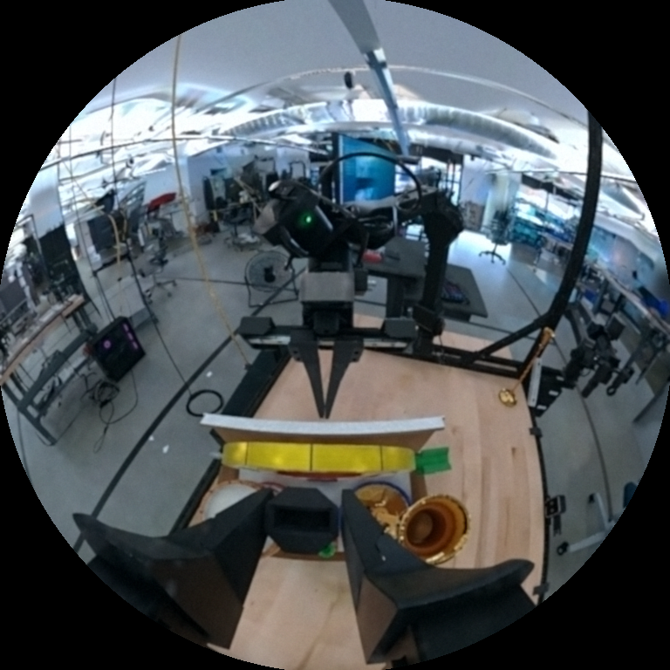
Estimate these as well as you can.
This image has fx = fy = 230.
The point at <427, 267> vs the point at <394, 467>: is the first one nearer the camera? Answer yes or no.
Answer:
No
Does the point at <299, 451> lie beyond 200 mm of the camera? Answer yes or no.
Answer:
No
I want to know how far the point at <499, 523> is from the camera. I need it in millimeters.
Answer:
274 mm
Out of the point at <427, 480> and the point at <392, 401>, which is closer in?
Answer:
The point at <427, 480>
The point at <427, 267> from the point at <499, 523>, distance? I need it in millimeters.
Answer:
586 mm
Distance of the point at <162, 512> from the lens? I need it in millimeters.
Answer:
800 mm
